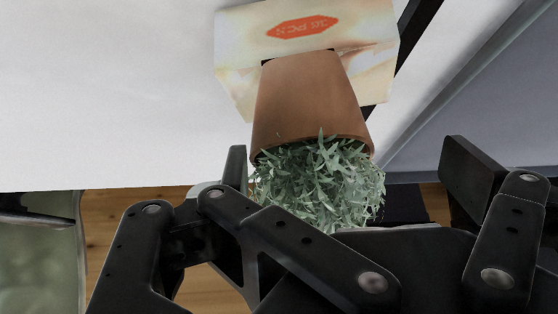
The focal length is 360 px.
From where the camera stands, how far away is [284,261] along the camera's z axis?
0.278 feet

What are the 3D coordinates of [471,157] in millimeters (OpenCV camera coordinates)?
(73, 0, 137)

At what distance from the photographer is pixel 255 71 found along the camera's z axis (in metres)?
0.271

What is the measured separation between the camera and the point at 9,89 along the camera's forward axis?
1.245ft

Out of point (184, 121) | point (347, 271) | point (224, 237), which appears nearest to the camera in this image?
point (347, 271)

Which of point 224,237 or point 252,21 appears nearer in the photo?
point 224,237

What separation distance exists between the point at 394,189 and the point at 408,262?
191.7 cm

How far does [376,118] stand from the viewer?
480 mm

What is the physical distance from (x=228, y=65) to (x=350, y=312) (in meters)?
0.227

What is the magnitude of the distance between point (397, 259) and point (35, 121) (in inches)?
19.43

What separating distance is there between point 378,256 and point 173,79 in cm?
33.8

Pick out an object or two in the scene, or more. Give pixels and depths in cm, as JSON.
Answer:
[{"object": "potted plant", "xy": [321, 110], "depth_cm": 22.0}]

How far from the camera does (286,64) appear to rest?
0.245 meters

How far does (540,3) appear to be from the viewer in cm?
26.4

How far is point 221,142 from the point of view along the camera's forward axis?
54.8 cm

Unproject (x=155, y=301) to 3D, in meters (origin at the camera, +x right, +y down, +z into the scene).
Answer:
(-0.026, 0.030, 0.076)

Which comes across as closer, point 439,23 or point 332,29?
point 332,29

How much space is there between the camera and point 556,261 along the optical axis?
123.7 centimetres
